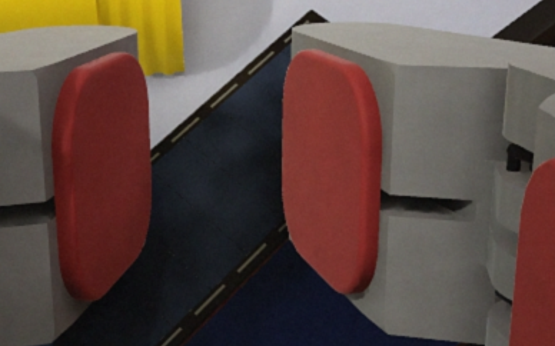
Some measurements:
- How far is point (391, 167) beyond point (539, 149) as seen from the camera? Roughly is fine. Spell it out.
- Three centimetres
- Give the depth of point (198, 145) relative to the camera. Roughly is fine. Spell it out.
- Sixteen centimetres
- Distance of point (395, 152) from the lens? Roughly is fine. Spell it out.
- Eleven centimetres
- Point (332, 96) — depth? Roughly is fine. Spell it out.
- Twelve centimetres
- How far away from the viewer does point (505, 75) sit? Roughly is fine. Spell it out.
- Ten centimetres
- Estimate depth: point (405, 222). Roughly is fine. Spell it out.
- Eleven centimetres
